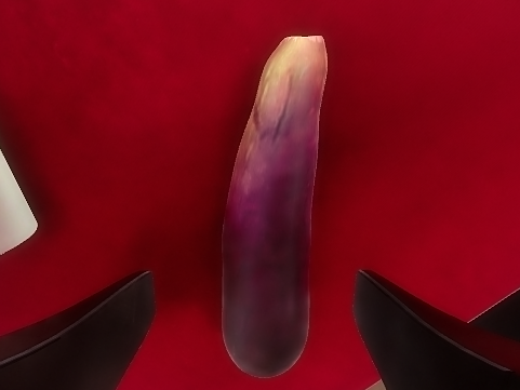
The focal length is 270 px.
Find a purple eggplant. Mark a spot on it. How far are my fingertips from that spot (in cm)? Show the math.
Where the fingertips would meet: at (254, 289), depth ≈ 11.7 cm
Purple eggplant: at (268, 196), depth ≈ 9.7 cm
Forward = object depth − fingertip depth = 9.7 − 11.7 = -2.0 cm
Right of the fingertips ≈ 0.6 cm
Down from the fingertips ≈ -4.0 cm
Straight-line distance = √(forward² + right² + down²) = √((-2.0)² + 0.6² + (-4.0)²) = 4.5 cm
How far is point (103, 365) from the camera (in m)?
0.082
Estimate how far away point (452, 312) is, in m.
0.167
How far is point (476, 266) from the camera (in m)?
0.154
